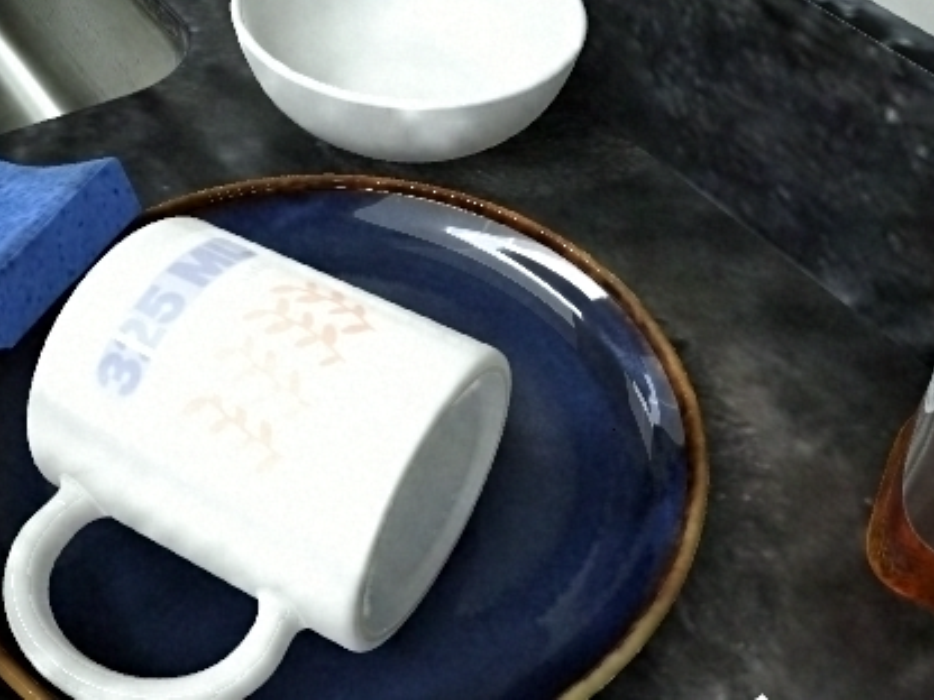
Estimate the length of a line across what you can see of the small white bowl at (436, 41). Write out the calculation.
Actual size ≈ 12.8 cm
Edges: (240, 40), (583, 40)
Size in pixels = 583 − 240 = 343 px
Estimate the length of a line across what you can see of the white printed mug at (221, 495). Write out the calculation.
Actual size ≈ 11.1 cm
Edges: (27, 411), (430, 586)
Size in pixels = √((430 − 27)² + (586 − 411)²) = 439 px
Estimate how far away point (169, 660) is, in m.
0.285
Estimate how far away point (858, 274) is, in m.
0.402
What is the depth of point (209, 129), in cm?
45.5
